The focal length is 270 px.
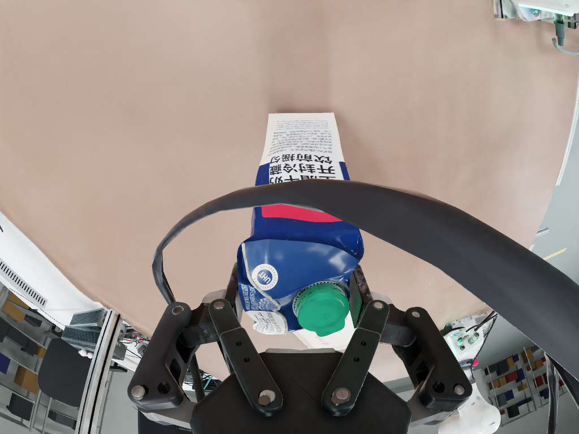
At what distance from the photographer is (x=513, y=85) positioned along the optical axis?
0.254 metres

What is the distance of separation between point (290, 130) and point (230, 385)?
212 millimetres

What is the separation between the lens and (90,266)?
0.521m

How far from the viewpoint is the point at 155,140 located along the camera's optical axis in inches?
12.71

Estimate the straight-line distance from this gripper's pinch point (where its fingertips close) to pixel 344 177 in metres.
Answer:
0.070

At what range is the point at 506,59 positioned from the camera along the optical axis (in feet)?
0.760

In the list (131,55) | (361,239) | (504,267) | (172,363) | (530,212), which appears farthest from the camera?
(530,212)

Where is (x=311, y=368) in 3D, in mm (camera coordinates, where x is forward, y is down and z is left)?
(97, 61, -9)

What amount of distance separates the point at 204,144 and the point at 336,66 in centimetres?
19.0

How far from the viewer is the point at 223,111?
11.89 inches

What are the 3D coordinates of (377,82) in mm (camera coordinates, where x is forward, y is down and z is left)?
(277, -156, -102)

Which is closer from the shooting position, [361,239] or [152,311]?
[361,239]

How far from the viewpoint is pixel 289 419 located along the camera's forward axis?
7.6 cm

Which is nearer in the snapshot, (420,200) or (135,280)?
(420,200)

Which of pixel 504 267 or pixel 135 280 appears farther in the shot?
pixel 135 280

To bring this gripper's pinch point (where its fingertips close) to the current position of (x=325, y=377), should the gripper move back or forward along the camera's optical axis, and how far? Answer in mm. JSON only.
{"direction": "back", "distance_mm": 84}

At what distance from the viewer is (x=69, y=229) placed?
0.438 metres

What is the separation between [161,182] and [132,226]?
0.132 metres

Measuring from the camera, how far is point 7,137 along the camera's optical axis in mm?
281

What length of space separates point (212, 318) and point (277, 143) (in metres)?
0.153

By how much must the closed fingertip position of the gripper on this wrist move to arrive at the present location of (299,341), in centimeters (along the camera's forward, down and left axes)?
(58.3, 34.1, -2.8)

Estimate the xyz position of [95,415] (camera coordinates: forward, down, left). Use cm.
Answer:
(43.1, 50.7, 49.7)

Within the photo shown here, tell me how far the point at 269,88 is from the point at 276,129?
0.077 m

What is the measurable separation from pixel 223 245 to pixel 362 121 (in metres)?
0.305

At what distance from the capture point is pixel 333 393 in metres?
0.080

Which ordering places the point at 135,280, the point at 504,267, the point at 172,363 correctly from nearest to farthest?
1. the point at 504,267
2. the point at 172,363
3. the point at 135,280

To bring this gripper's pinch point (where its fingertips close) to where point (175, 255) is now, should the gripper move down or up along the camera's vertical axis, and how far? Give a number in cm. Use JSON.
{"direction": "down", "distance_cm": 3.9}
